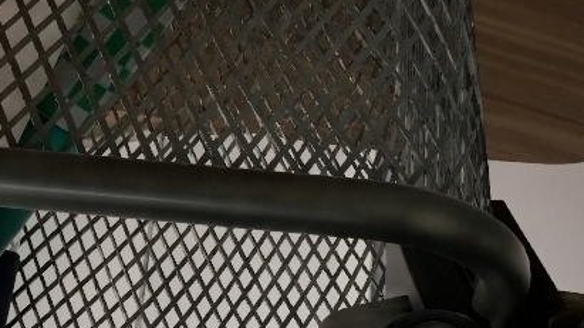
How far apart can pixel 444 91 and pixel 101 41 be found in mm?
37

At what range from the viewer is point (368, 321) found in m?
0.139

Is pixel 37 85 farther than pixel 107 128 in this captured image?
Yes

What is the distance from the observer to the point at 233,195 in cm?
11.3

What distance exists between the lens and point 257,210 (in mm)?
113

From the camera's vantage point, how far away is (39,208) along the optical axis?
11.5 centimetres

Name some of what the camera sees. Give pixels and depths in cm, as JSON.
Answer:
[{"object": "mesh pen holder", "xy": [431, 202], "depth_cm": 11.5}]

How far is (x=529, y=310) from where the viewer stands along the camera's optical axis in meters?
0.134

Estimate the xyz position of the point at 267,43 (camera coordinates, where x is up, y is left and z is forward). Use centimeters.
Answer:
(1.3, 0.3, 12.8)

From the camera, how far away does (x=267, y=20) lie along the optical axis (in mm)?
129

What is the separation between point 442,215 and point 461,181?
3.9 cm

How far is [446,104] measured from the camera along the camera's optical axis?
16.6cm

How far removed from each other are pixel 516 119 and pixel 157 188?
21.2 centimetres

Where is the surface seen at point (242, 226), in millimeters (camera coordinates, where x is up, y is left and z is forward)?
(-6, 5, 114)

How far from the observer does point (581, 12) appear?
0.879 ft

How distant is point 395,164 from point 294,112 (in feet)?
0.039

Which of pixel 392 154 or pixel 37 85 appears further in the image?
pixel 37 85
